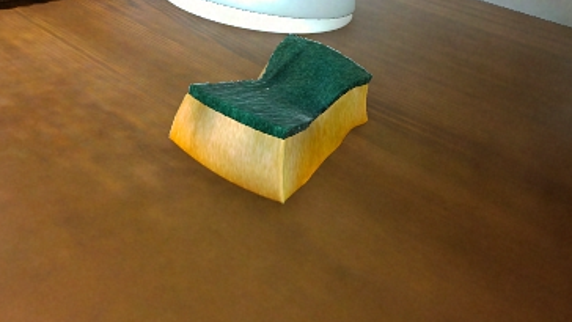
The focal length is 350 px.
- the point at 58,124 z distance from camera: 15.3 cm
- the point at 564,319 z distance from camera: 12.2 cm
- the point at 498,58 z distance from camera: 32.9 cm
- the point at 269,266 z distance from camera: 11.6 cm
